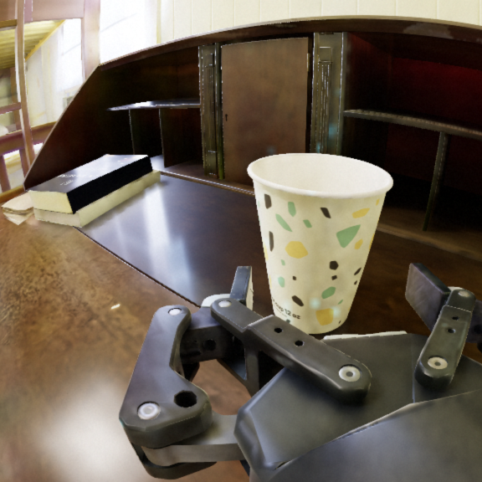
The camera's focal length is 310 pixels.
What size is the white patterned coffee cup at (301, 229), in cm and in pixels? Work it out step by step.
True span ≈ 12.2 cm
Endpoints: (274, 312), (327, 154)
Span in pixels = √((327 - 274)² + (312 - 154)²) = 167 px
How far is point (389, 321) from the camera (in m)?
0.225
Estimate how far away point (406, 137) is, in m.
0.533
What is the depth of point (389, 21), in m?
0.260
